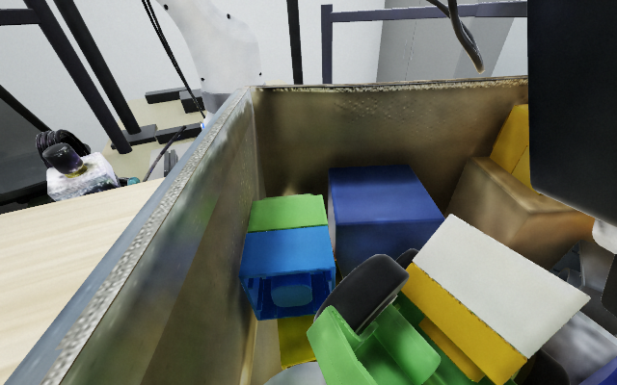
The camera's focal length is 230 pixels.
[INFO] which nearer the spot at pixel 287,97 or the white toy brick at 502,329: The white toy brick at 502,329.
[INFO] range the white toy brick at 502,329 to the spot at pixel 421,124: 4 in.
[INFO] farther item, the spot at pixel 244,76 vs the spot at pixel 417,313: The spot at pixel 244,76.
